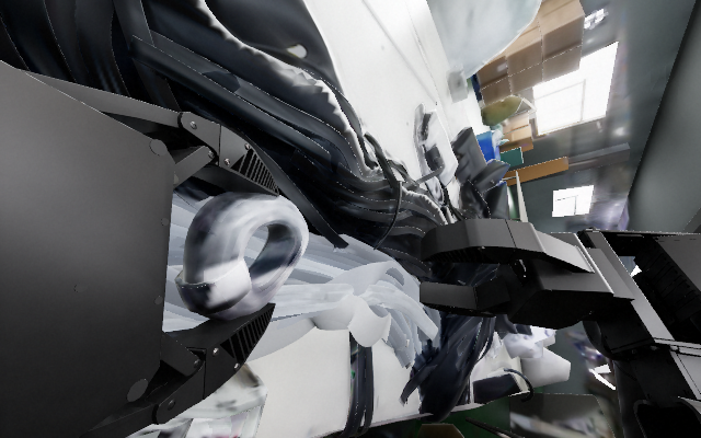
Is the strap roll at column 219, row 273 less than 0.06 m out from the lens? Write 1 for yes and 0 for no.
0
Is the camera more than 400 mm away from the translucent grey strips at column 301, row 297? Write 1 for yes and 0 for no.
0
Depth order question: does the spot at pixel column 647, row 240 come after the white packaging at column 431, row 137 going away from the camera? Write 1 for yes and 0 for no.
0
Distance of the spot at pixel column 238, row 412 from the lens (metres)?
0.201
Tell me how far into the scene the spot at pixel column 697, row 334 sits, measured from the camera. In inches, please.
6.6
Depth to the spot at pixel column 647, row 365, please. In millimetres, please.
146
